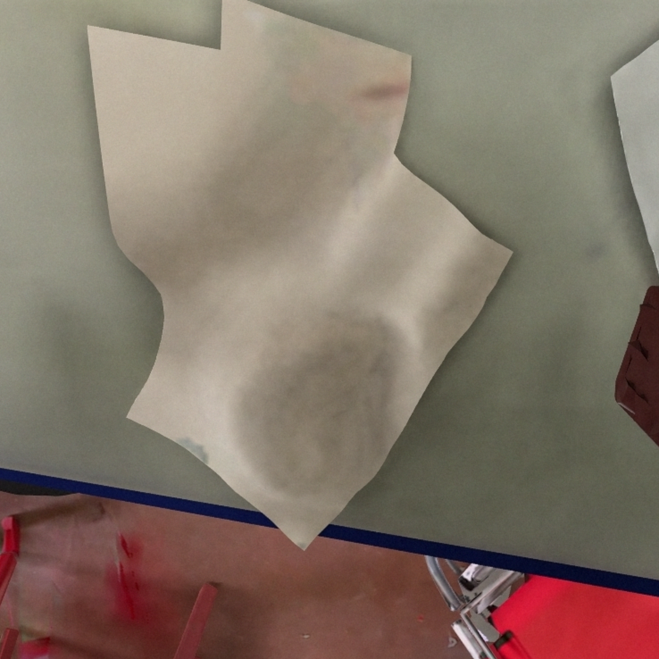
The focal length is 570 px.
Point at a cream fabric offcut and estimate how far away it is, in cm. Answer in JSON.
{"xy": [310, 224], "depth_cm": 9.8}
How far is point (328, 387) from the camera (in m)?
0.11
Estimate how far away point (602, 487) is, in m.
0.12
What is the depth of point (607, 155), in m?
0.09
